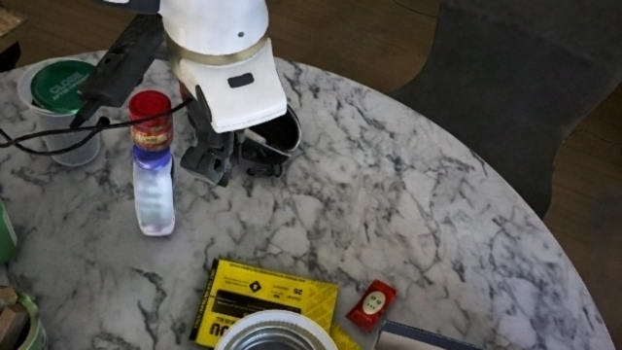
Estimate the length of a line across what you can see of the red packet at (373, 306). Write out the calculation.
True span ≈ 3.1 cm
Endpoints: (361, 297), (382, 312)
Span in the image = √((382 - 361)² + (312 - 297)²) = 26 px
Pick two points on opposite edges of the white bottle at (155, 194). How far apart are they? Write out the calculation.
True span ≈ 4.8 cm
Endpoints: (134, 194), (175, 194)
Span in the image = 175 - 134 = 41 px
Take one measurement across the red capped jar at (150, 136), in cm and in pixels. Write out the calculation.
True span ≈ 4.5 cm
Endpoints: (133, 141), (172, 130)
Span in the image = √((172 - 133)² + (141 - 130)²) = 41 px
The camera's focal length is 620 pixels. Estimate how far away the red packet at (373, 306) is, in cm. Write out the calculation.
Depth = focal length · true span / span in the image = 620 · 3.1 / 26 = 73.9 cm
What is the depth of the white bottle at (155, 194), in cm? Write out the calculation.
Depth = focal length · true span / span in the image = 620 · 4.8 / 41 = 72.6 cm
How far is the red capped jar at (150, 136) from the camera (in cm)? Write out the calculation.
Depth = focal length · true span / span in the image = 620 · 4.5 / 41 = 68.0 cm
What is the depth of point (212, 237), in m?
0.787
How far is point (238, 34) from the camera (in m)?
0.494
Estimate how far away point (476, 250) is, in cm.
83.1
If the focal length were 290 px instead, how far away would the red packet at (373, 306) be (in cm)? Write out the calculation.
Depth = focal length · true span / span in the image = 290 · 3.1 / 26 = 34.6 cm
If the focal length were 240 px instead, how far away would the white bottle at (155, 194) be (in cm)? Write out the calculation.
Depth = focal length · true span / span in the image = 240 · 4.8 / 41 = 28.1 cm
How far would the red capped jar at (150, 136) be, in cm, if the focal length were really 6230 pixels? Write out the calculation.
Depth = focal length · true span / span in the image = 6230 · 4.5 / 41 = 683.8 cm
